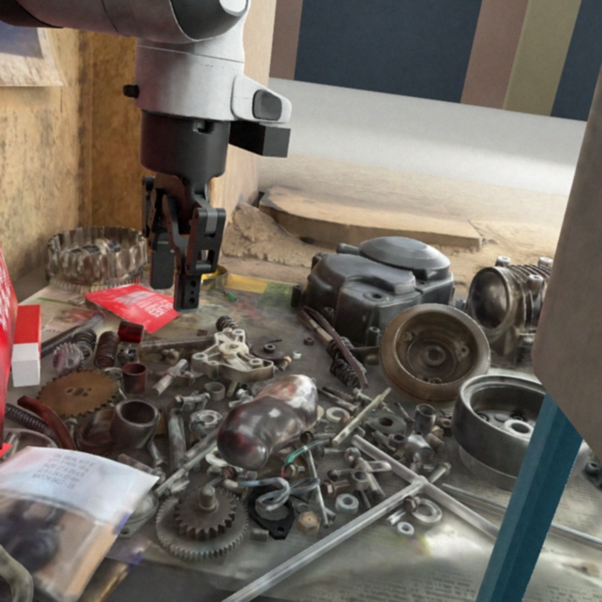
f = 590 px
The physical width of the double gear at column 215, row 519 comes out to 6 cm.
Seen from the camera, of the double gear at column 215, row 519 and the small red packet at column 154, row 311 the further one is the small red packet.
